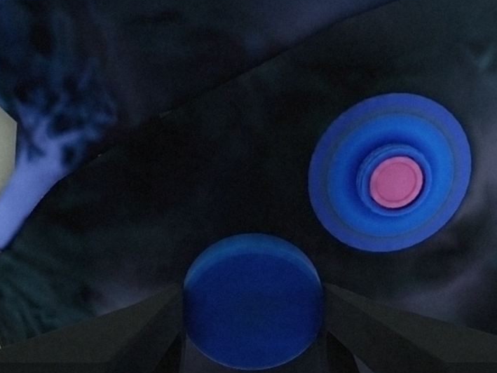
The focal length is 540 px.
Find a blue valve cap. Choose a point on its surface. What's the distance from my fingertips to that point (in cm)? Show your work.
Where the fingertips would meet: pixel (251, 305), depth ≈ 14.4 cm
Blue valve cap: pixel (254, 278), depth ≈ 13.1 cm
Ahead = object depth - fingertip depth = 13.1 - 14.4 = -1.3 cm
Right of the fingertips ≈ 0.0 cm
Down from the fingertips ≈ -0.8 cm
Straight-line distance = √(ahead² + right² + down²) = √((-1.3)² + 0.0² + (-0.8)²) = 1.5 cm
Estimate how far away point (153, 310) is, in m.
0.101
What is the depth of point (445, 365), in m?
0.067
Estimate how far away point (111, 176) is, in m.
0.166
